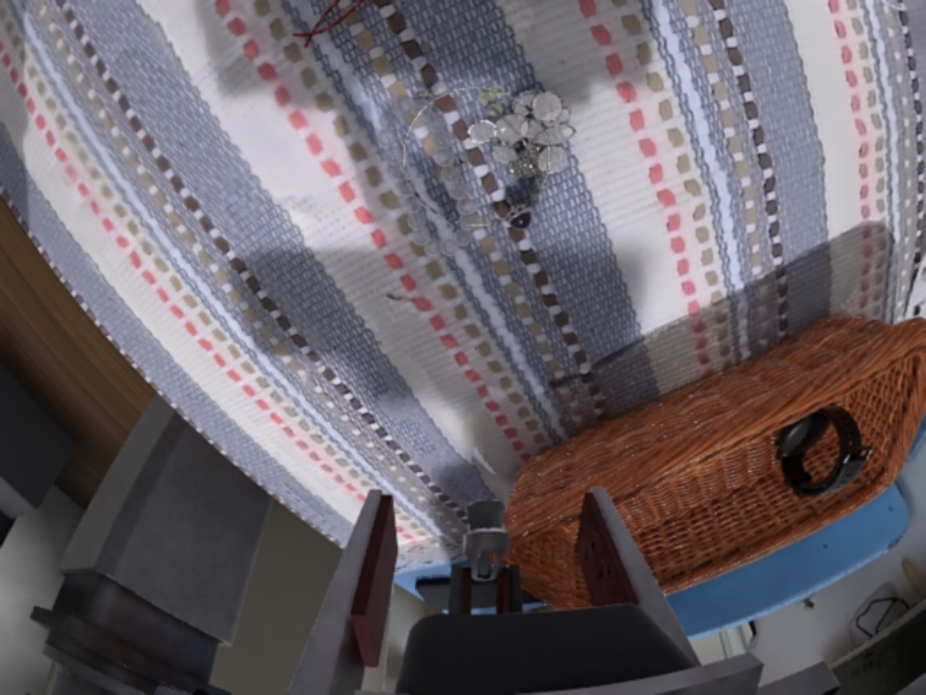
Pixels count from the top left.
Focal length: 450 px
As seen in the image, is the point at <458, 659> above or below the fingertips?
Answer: Below.
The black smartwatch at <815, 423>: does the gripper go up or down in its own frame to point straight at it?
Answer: Down.
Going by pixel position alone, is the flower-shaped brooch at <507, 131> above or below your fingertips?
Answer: Above.
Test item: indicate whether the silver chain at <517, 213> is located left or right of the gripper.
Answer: Right.
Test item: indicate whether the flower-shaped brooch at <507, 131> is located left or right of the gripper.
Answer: Right.
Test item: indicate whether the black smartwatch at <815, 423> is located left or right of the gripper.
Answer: Right.
